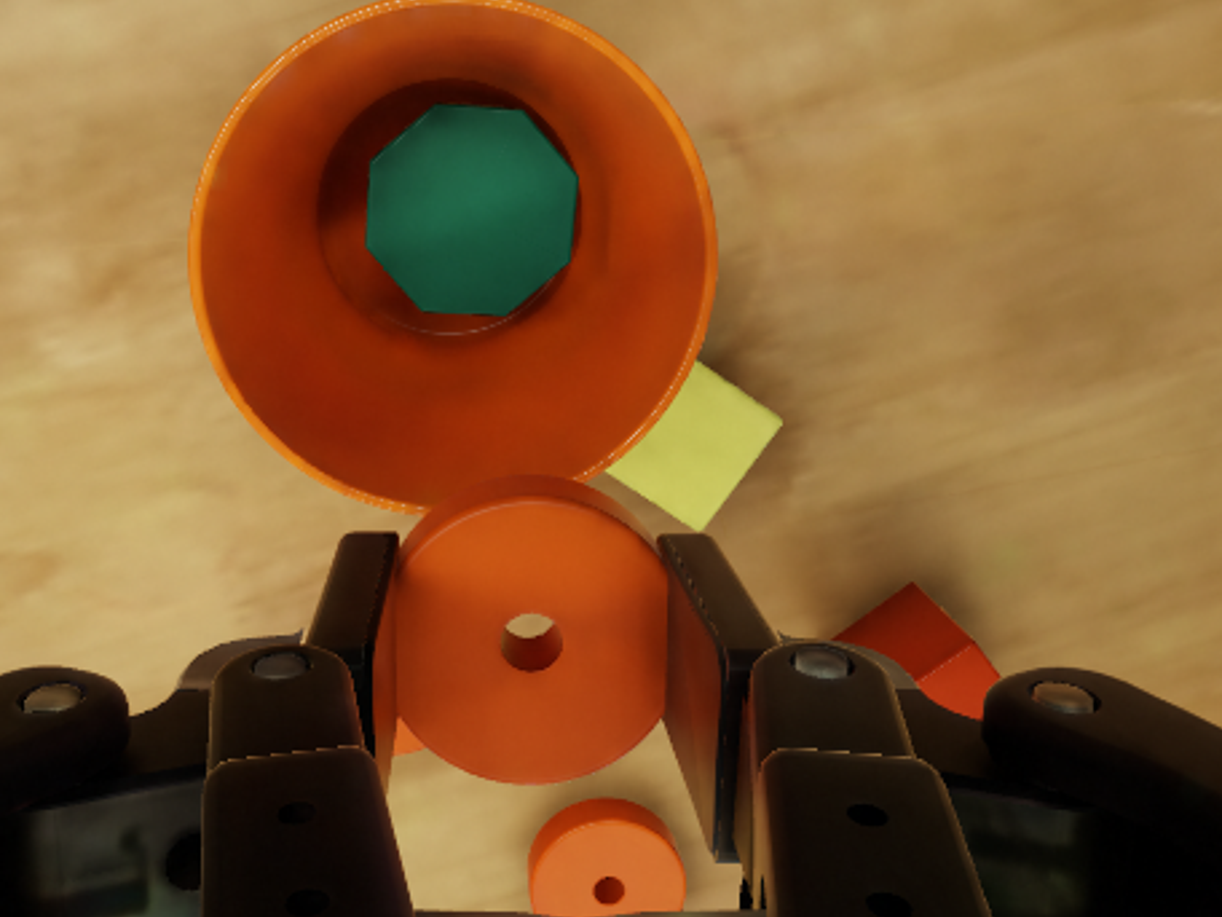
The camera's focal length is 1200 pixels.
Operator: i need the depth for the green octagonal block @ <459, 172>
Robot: Roughly 21.2 centimeters.
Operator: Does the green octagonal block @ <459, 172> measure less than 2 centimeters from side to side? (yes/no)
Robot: No.
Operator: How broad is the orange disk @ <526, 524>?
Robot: Roughly 3.2 centimeters.
